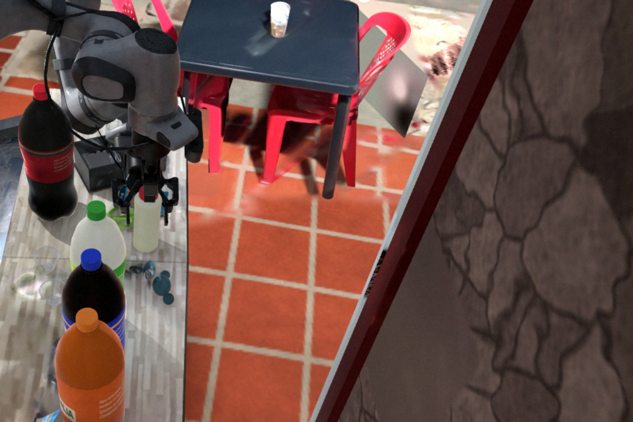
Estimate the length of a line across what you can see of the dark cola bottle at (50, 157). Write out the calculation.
Actual size ≈ 9.7 cm
Edges: (24, 162), (73, 154)
Size in pixels = √((73 - 24)² + (162 - 154)²) = 50 px
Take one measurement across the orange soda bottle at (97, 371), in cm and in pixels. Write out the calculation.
Actual size ≈ 10.1 cm
Edges: (55, 371), (124, 371)
Size in pixels = 124 - 55 = 69 px
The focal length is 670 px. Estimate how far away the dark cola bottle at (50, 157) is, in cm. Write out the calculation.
Distance from the camera = focal length · actual size / size in pixels = 670 · 9.7 / 50 = 130.0 cm
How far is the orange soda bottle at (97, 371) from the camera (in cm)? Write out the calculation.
Distance from the camera = focal length · actual size / size in pixels = 670 · 10.1 / 69 = 98.1 cm
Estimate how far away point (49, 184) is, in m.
1.374
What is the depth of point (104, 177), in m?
1.542
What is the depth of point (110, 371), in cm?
97.6
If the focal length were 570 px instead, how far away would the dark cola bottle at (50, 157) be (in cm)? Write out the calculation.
Distance from the camera = focal length · actual size / size in pixels = 570 · 9.7 / 50 = 110.6 cm
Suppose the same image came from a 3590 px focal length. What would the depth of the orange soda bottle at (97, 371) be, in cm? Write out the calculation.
Distance from the camera = focal length · actual size / size in pixels = 3590 · 10.1 / 69 = 525.5 cm
